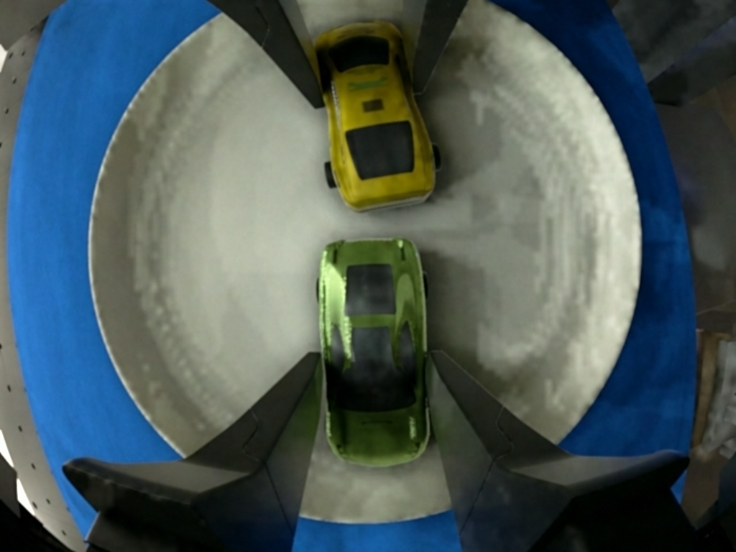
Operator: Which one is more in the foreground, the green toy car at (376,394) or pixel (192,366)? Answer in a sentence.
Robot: Depth-wise, of the green toy car at (376,394) and pixel (192,366), the nearer is the green toy car at (376,394).
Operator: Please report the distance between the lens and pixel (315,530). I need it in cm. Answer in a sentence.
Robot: Looking through the camera, pixel (315,530) is about 12.3 cm away.
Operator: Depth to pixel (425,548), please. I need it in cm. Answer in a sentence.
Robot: The range from the camera to pixel (425,548) is 12.0 cm.
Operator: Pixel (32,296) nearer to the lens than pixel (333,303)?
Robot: nope
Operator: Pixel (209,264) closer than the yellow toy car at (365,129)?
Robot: nope
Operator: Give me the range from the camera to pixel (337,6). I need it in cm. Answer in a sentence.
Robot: Pixel (337,6) lies at roughly 11.0 cm from the camera.
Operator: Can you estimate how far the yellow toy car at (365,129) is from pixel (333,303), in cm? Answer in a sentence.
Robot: The direct distance between pixel (333,303) and the yellow toy car at (365,129) works out to 5.3 cm.
